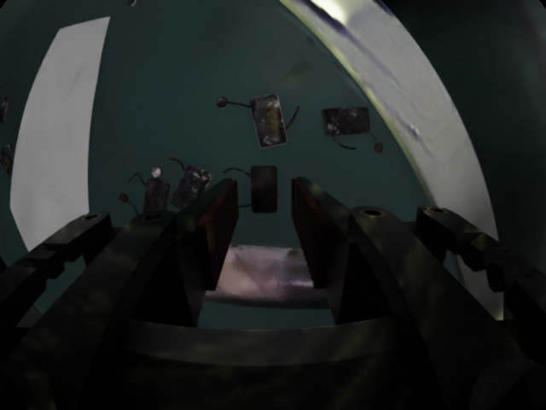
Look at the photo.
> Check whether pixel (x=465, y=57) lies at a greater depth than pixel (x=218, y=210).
Yes
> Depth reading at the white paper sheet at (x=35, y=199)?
14.0 cm
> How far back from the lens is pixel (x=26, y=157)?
12.8 cm
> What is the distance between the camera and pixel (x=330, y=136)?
13.6 cm
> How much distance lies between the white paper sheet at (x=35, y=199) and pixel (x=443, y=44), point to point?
38.8 cm
